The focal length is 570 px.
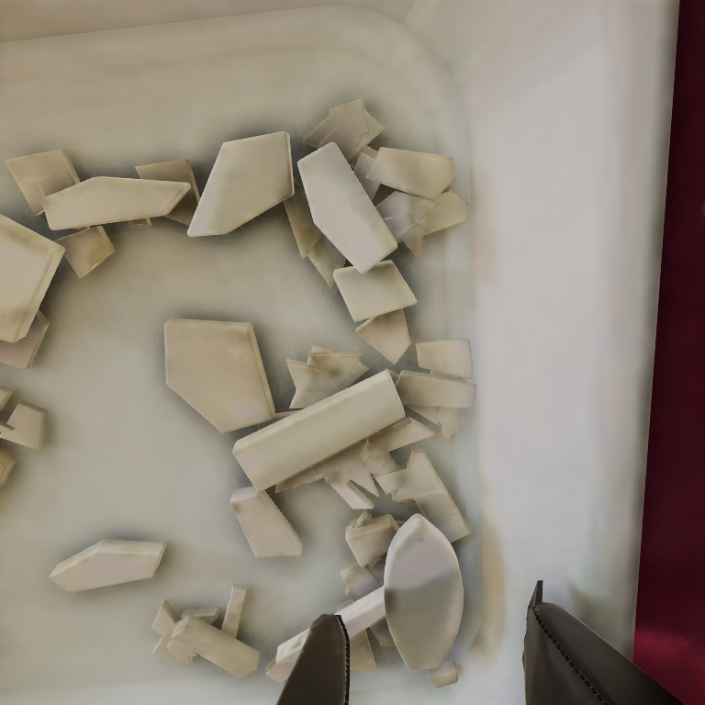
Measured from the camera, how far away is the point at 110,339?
3.58 inches

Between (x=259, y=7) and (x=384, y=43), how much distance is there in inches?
0.66

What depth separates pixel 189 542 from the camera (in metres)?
0.103

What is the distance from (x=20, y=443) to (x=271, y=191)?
60mm

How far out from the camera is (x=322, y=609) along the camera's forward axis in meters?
0.107

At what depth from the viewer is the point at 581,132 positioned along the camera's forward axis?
0.214ft

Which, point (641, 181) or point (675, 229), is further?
point (675, 229)

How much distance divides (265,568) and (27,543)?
1.69 inches

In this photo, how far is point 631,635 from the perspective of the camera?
8.4 cm

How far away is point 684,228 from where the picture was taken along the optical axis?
0.294 ft

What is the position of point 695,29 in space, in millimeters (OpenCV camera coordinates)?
(49, -46, 81)

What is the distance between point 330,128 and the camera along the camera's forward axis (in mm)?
79

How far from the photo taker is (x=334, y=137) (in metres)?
0.079

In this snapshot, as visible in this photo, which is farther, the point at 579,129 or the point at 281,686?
the point at 281,686

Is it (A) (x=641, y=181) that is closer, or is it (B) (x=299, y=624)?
(A) (x=641, y=181)

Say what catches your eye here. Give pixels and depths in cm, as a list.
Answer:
- beige offcut (222, 381): 8.9 cm

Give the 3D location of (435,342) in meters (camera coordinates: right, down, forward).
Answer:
(0.013, -0.002, 0.089)

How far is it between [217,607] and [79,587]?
0.080ft
